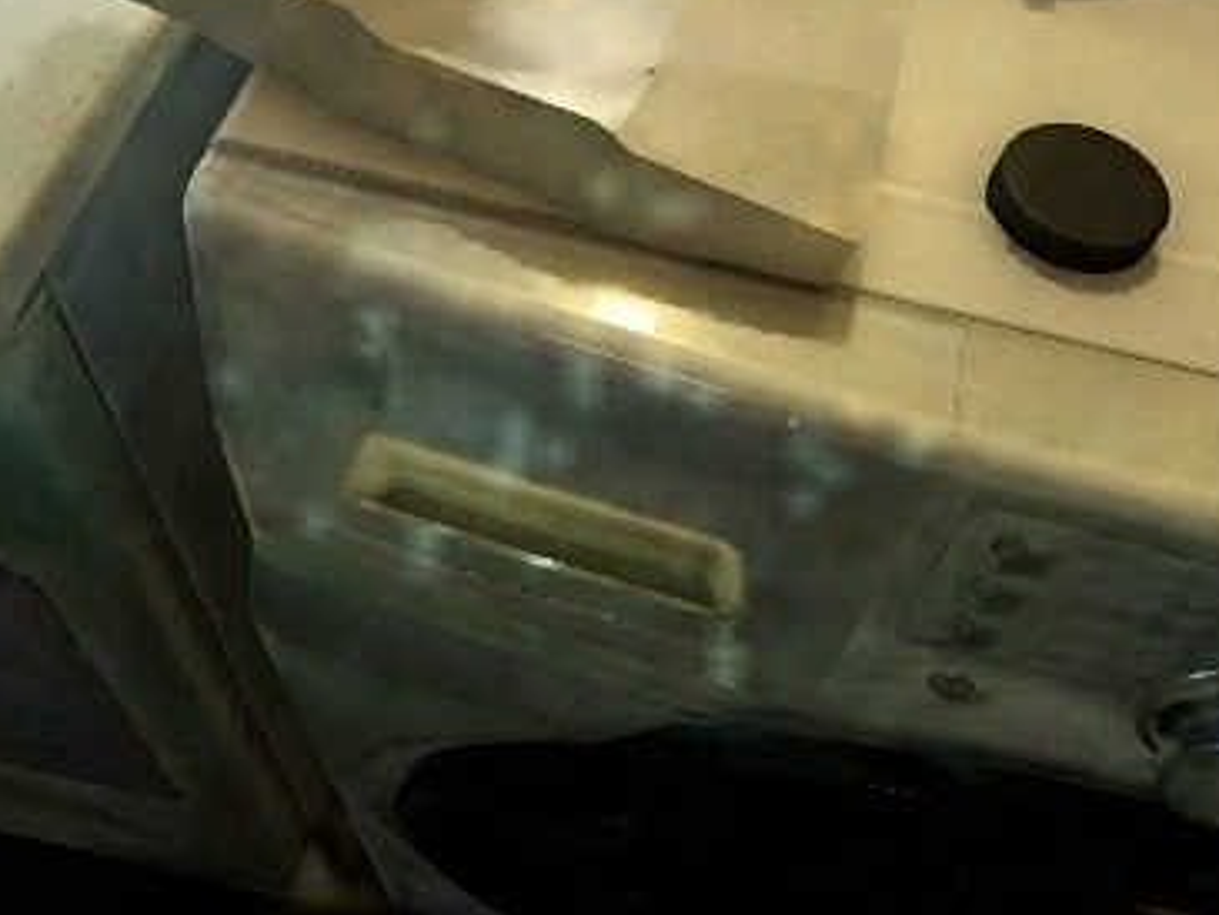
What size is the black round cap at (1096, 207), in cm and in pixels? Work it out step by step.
True span ≈ 5.1 cm
Opposite edges: (998, 158), (1158, 238)
Span in pixels = √((1158 − 998)² + (238 − 158)²) = 179 px
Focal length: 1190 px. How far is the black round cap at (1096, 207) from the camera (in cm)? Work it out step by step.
Distance = focal length × true span ÷ span in pixels = 1190 × 5.1 ÷ 179 = 33.9 cm
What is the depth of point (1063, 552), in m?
0.323
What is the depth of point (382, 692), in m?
0.501
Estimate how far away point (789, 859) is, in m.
0.555
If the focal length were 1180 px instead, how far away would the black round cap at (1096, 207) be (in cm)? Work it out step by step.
Distance = focal length × true span ÷ span in pixels = 1180 × 5.1 ÷ 179 = 33.6 cm
